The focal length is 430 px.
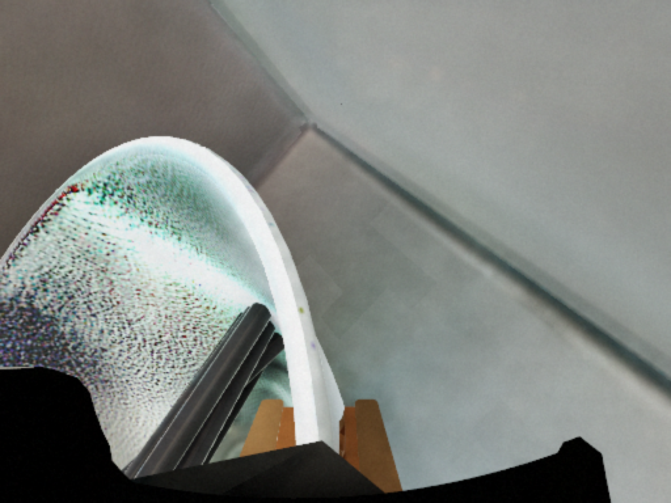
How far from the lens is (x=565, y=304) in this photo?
148 millimetres

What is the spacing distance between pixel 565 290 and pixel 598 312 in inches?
0.47

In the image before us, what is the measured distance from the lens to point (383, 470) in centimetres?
6.5

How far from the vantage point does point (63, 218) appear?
6.37 inches

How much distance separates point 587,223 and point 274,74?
0.612 feet

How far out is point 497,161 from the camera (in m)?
0.104

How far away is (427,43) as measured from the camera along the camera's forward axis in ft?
0.277

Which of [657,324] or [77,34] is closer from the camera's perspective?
[657,324]

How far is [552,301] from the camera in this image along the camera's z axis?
0.151 metres

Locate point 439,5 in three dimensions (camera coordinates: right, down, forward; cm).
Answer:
(1.7, -4.1, 7.1)

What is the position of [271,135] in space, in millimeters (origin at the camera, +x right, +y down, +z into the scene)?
(-38, -70, 256)

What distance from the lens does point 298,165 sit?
0.833 feet

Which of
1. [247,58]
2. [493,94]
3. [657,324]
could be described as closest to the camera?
[493,94]

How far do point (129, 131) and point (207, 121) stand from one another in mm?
40

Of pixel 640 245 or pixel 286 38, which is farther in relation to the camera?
pixel 286 38

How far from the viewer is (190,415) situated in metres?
0.134

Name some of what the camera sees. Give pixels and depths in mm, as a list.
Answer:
- black chopstick (197, 413): 135 mm

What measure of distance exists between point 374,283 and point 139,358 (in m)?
0.112
